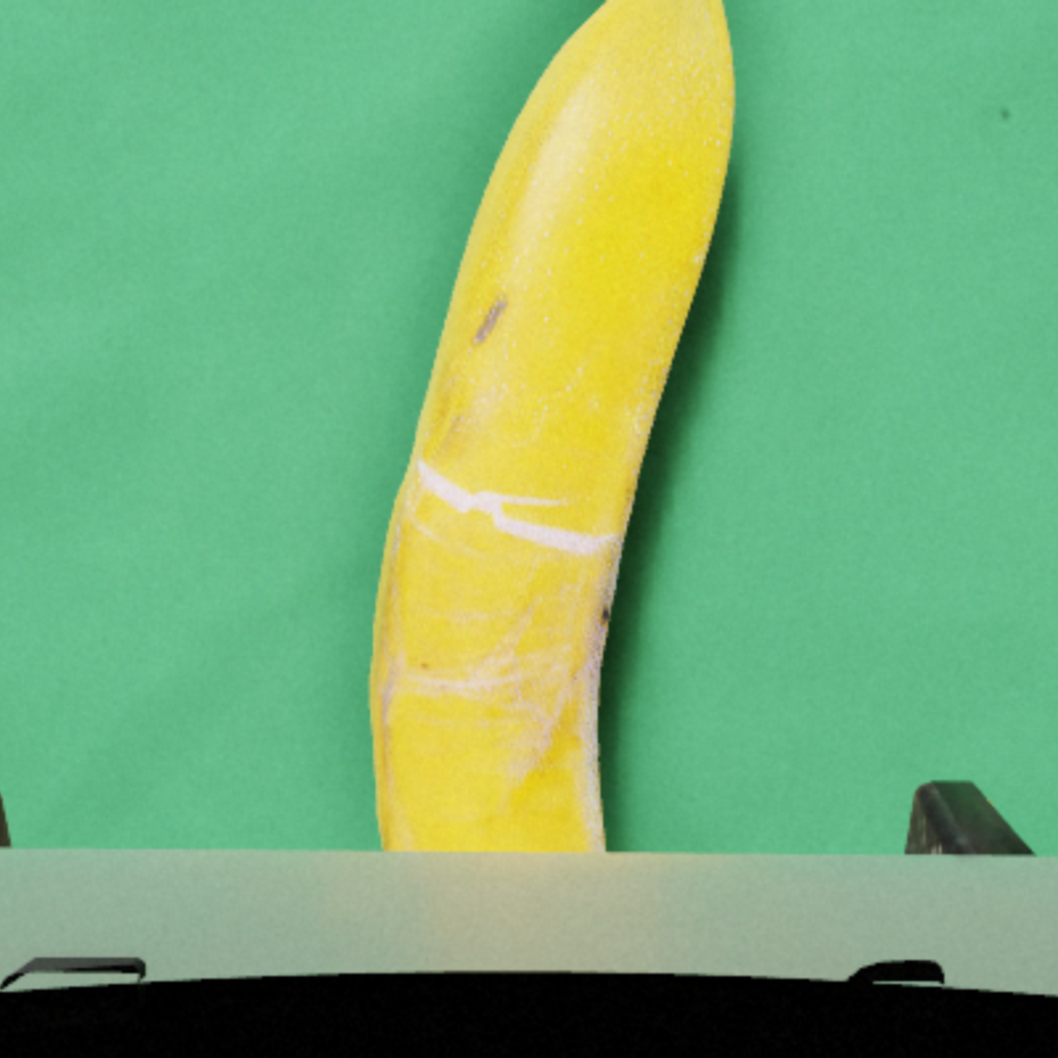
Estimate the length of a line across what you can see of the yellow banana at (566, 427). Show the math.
Physical size ≈ 3.1 cm
Edge pixels: (423, 402), (647, 442)
Size in the image = sqrt((647 - 423)^2 + (442 - 402)^2) = 228 px
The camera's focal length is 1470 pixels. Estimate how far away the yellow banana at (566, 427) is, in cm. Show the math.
Distance = focal length * physical size / size in the image = 1470 * 3.1 / 228 = 20.0 cm
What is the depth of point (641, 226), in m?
0.192
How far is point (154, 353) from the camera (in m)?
0.219
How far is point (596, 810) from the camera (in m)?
0.198
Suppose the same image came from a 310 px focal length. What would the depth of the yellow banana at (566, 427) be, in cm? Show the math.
Distance = focal length * physical size / size in the image = 310 * 3.1 / 228 = 4.2 cm
